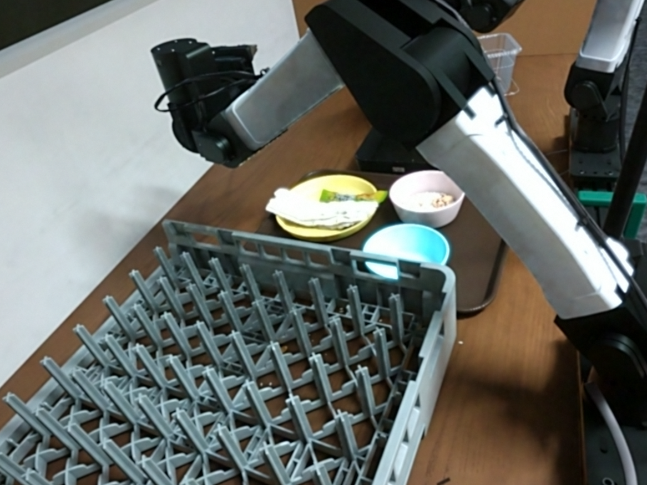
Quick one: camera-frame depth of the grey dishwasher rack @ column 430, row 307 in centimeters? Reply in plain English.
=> Somewhere near 59.2 centimetres.
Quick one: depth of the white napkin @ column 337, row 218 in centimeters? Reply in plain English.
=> Somewhere near 78.4 centimetres.
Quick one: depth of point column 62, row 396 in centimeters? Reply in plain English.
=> Somewhere near 63.1 centimetres.
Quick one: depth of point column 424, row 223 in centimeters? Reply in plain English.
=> Somewhere near 74.6 centimetres.
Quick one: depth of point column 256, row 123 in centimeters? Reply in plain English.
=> Somewhere near 49.2 centimetres.
